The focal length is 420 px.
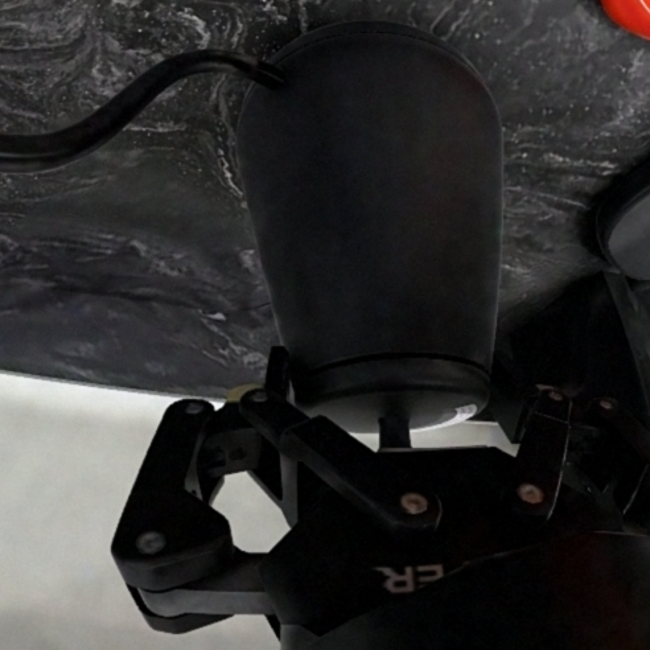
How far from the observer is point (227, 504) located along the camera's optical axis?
14.92 inches

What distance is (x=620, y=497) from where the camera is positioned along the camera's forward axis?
9.8cm

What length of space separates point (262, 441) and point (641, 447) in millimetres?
111

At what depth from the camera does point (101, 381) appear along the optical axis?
1.215 ft

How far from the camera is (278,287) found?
0.15 meters

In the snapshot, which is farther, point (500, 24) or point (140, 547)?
point (500, 24)

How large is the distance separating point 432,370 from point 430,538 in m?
0.06

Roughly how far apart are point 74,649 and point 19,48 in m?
0.47

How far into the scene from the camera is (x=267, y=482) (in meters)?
0.11

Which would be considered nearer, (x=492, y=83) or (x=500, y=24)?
(x=500, y=24)

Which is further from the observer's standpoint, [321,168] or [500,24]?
[500,24]

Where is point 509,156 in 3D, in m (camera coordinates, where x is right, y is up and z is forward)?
(0.130, 0.122, 0.261)

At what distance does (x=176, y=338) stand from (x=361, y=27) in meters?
0.35

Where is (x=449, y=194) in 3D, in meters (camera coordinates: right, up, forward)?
(0.043, 0.046, 0.137)

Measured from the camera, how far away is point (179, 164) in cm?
26.7

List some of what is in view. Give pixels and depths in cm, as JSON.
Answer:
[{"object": "black kettle", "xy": [370, 151], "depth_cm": 13.7}]

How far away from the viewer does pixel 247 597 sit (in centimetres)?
6.5

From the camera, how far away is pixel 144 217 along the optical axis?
12.25 inches
